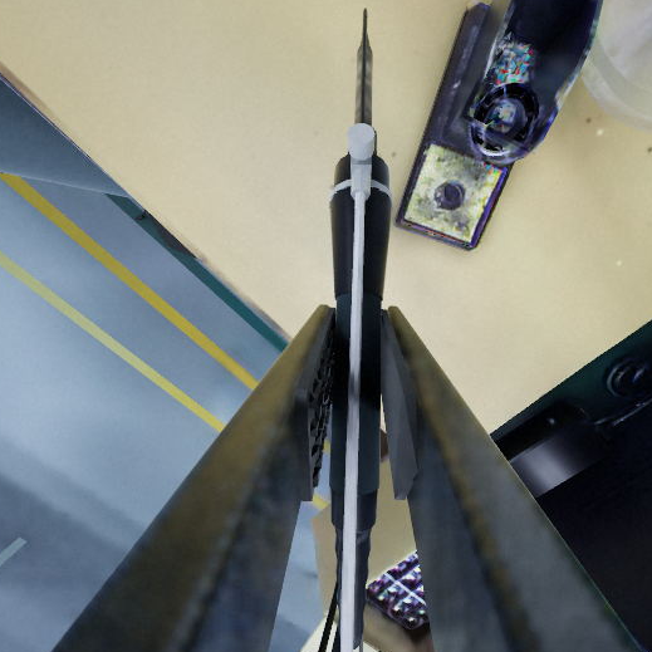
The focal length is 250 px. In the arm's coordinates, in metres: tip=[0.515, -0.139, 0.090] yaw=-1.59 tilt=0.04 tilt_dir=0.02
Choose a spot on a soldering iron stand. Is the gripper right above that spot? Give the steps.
Soldering iron stand: at (550, 0)
Going straight down, the gripper lands at: (359, 283)
Gap right in the image ≈ 0.106 m
Gap up in the image ≈ 0.172 m
Image right, in the arm's axes = (cos(yaw), sin(yaw)) = (cos(-1.59), sin(-1.59)) = (-0.019, -1.000)
Image up, in the arm's axes = (-sin(yaw), cos(yaw)) = (1.000, -0.019)
Move = gap right × image right + gap up × image up = 0.106 × (-0.019, -1.000) + 0.172 × (1.000, -0.019) = (0.170, -0.109) m
New position = tip + move = (0.515, -0.139) + (0.170, -0.109) = (0.685, -0.248) m
Distance to move = √(0.170² + (-0.109)²) = 0.202 m
Lined up (within 0.02 m)? 0.202 ≥ 0.02, so no
